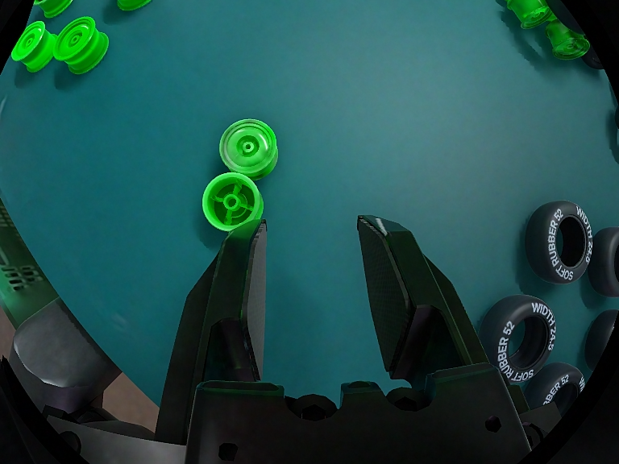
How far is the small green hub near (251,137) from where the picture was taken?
142 mm

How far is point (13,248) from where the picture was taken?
549 mm

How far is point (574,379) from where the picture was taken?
136 mm

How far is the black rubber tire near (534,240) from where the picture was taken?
147 mm

